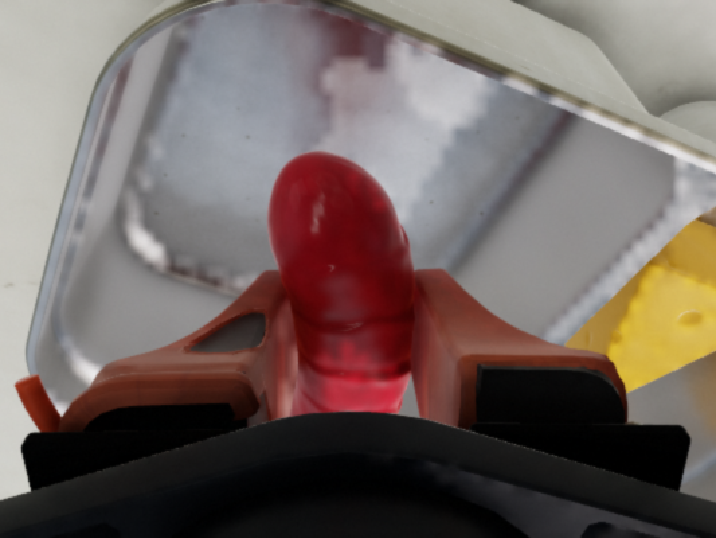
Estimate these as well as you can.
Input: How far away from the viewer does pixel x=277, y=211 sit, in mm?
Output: About 147 mm
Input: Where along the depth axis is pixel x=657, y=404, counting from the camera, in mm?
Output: About 280 mm
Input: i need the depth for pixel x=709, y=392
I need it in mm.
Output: About 261 mm
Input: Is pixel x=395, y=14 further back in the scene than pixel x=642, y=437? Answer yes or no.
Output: Yes
